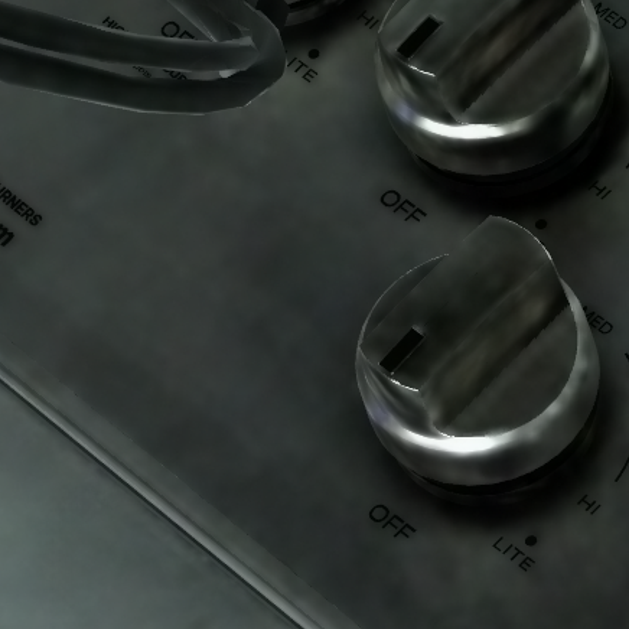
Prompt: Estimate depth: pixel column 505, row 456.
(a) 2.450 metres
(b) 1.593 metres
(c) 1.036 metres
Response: c

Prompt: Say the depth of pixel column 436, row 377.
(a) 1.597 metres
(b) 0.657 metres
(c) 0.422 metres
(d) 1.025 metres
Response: d

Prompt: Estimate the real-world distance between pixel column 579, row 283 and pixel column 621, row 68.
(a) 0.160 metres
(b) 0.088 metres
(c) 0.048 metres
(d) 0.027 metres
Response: c

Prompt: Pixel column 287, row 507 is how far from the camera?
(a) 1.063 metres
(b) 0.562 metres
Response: a

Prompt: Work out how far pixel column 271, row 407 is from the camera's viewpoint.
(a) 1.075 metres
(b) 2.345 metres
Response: a

